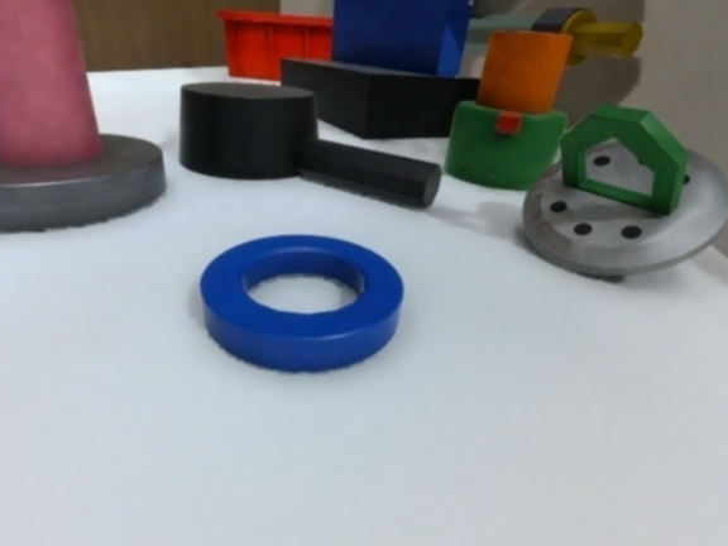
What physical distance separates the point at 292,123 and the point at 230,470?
0.416 feet

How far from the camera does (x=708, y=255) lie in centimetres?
12.4

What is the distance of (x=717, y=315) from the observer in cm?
9.4

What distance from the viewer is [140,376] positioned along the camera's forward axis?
0.059 meters

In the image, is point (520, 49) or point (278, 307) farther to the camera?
point (520, 49)

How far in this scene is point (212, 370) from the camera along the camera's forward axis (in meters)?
0.061

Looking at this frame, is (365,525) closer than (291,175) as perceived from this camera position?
Yes

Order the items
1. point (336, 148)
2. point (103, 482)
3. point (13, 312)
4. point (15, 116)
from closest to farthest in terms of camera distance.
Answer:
point (103, 482) < point (13, 312) < point (15, 116) < point (336, 148)

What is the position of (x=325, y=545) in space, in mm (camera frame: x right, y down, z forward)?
(-4, 29, 42)

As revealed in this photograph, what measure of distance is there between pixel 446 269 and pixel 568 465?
0.052 m

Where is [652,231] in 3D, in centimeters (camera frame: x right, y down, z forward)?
(6.6, -1.0, 9.9)

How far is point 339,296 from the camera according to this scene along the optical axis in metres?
0.084

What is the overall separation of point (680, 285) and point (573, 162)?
0.131ft

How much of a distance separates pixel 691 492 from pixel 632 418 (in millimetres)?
11

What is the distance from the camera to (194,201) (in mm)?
122

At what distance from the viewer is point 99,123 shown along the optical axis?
0.209 m

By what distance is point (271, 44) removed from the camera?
48.4 cm
